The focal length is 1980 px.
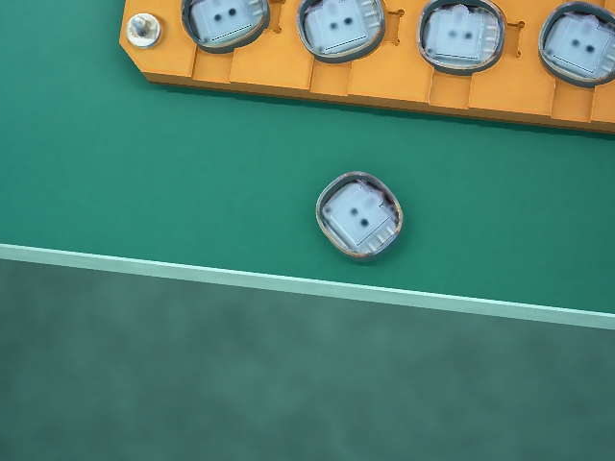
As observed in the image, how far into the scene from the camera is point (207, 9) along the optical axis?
666mm

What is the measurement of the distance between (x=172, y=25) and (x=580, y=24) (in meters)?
0.136

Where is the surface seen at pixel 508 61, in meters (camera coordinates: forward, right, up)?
(0.648, 0.066, 0.055)

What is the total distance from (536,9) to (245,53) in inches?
3.84

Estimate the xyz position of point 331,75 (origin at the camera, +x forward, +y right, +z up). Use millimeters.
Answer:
(658, 8, 52)

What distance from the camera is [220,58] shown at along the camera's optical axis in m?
0.665

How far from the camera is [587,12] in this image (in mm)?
650

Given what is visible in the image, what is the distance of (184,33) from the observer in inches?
26.17

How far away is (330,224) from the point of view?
65.7cm

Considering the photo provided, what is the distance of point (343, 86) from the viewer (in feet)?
2.155

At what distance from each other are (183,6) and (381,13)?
0.219 ft

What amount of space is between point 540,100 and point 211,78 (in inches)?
4.34

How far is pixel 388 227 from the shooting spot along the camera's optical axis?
655 millimetres

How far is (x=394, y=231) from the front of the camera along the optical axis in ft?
2.146

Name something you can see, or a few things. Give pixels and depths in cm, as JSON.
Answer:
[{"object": "grey round component", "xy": [473, 29], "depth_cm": 65.2}, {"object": "rounded component", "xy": [356, 207], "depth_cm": 65.6}]
